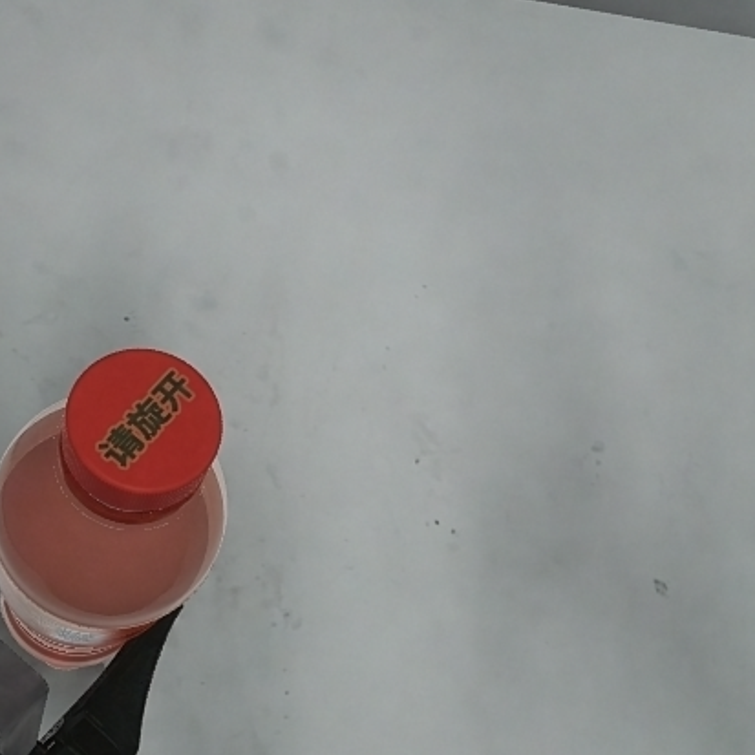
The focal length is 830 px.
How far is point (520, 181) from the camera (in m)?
0.539
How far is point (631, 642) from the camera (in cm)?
45.8
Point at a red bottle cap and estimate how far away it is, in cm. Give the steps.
Position in the image: (127, 399)
Edges: (142, 349), (142, 511)
Span in the image = 511 - 349 = 162 px
Physical span: about 3.1 cm
Distance = focal length * physical span / span in the image = 830 * 3.1 / 162 = 15.9 cm
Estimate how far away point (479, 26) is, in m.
0.572
